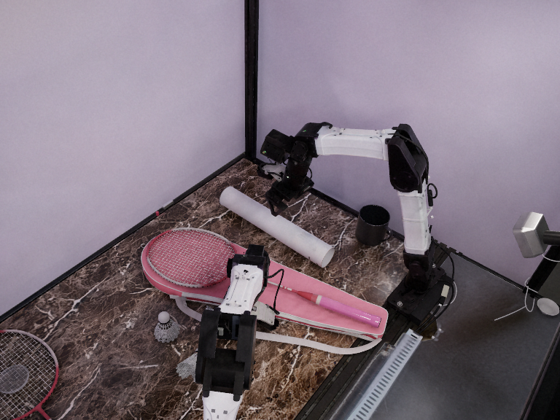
Operator: Where along the depth axis is the dark cup at [370, 216], counting from the camera?
A: 4283 mm
B: 1455 mm
C: 2086 mm
D: 2989 mm
Robot: B
Operator: the depth at the badminton racket at [39, 408]?
A: 1020 mm
B: 562 mm
Robot: A
Operator: The white shuttlecock tube at [282, 229]: how much farther than pixel [429, 202]?
A: 148 mm
B: 397 mm
C: 242 mm
D: 649 mm
Robot: C
Operator: How far is pixel [216, 211] from me, looking through this camera?
A: 1502 mm
B: 3055 mm
Robot: A
